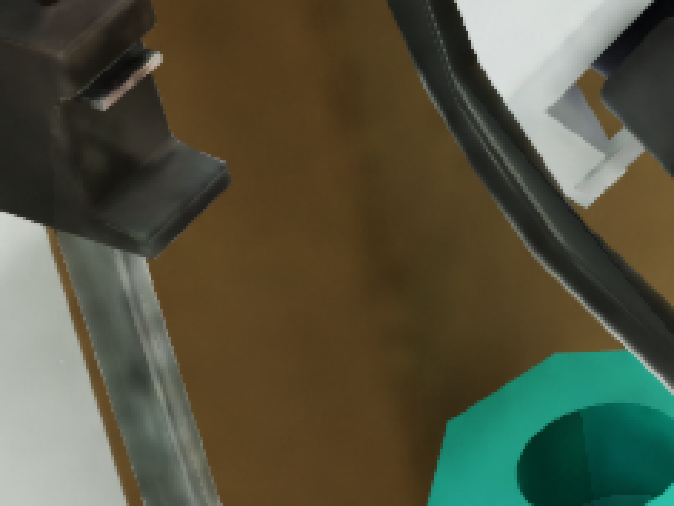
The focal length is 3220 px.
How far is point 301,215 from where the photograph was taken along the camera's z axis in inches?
46.72

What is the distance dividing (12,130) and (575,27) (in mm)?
182

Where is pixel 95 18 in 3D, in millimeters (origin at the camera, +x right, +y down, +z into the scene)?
(-38, -37, 518)

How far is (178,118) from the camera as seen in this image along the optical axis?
119.9 cm

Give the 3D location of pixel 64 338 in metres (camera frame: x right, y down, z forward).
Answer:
(-0.135, 0.042, 1.613)

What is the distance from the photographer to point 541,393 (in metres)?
1.21

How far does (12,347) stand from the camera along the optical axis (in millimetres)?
1615

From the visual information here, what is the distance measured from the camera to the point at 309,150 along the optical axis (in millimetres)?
1159

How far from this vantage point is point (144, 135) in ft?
1.77

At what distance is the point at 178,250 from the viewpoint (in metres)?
1.25

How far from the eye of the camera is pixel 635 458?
1207mm

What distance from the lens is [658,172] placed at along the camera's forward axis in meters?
1.32

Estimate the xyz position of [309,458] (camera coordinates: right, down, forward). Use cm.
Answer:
(-1.1, 8.1, 128.2)
